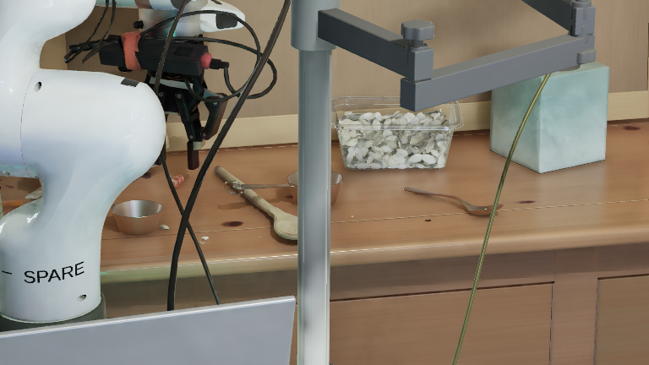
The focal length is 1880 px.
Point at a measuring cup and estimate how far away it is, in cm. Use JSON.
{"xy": [291, 181], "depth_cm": 239.6}
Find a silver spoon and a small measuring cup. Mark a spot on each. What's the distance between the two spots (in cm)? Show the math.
Silver spoon: pixel (481, 209), depth ≈ 232.3 cm
Small measuring cup: pixel (134, 217), depth ≈ 226.4 cm
Offset across the image ≈ 42.2 cm
Depth offset = 232.3 - 226.4 = 5.9 cm
Distance = √(offset across the image² + depth offset²) = √(42.2² + 5.9²) = 42.6 cm
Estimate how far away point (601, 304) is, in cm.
240.7
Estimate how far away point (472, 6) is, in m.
2.601
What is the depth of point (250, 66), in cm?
256.8
